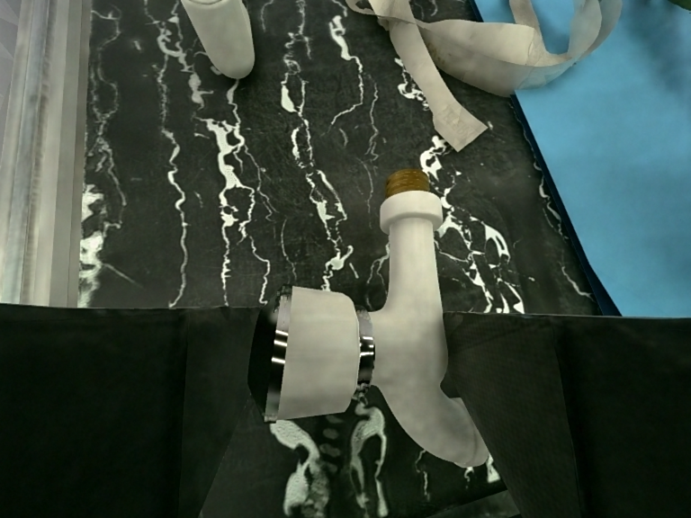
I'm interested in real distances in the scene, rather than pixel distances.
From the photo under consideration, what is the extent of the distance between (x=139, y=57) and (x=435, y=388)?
307 millimetres

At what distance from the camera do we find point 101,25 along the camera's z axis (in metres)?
0.18

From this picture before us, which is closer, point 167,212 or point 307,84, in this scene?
point 167,212

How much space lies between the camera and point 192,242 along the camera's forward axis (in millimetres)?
142

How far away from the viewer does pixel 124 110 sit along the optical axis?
16.2 cm

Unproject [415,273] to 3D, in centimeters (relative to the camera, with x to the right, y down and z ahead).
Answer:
(2.7, 0.6, 8.1)

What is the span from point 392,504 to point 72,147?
0.34 m

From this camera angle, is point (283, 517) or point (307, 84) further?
point (307, 84)

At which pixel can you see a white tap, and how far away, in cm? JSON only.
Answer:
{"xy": [344, 355], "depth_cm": 5.6}

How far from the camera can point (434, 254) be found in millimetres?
87

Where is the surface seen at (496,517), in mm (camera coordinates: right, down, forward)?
(90, 154, 126)

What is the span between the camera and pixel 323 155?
16.2 cm

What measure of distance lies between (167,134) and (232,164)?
5.5 centimetres

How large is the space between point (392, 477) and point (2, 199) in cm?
35.9

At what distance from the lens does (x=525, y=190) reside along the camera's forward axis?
0.17 meters

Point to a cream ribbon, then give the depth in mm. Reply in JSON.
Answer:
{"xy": [426, 47], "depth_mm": 182}

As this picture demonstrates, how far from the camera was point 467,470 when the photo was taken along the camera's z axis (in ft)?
0.40

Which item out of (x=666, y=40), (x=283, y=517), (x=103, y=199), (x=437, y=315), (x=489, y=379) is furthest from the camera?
(x=666, y=40)

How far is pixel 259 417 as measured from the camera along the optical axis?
12.2 centimetres
